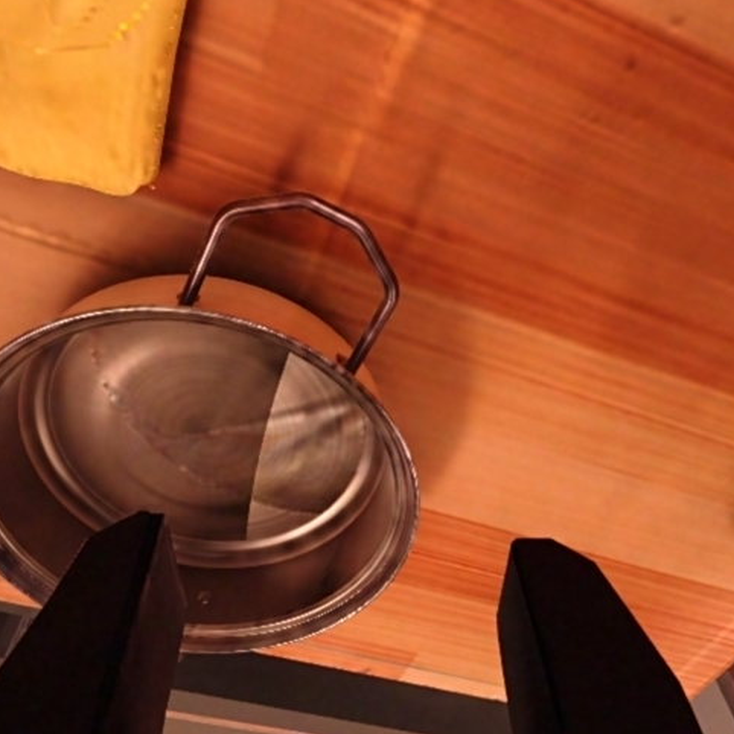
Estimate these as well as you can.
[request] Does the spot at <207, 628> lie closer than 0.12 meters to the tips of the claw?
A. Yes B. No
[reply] A
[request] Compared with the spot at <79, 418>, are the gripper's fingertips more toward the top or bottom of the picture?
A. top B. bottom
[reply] B
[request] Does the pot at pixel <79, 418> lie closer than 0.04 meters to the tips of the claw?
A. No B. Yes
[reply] A
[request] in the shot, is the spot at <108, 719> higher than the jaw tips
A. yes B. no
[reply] B
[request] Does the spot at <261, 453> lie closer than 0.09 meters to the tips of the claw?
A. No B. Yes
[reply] B
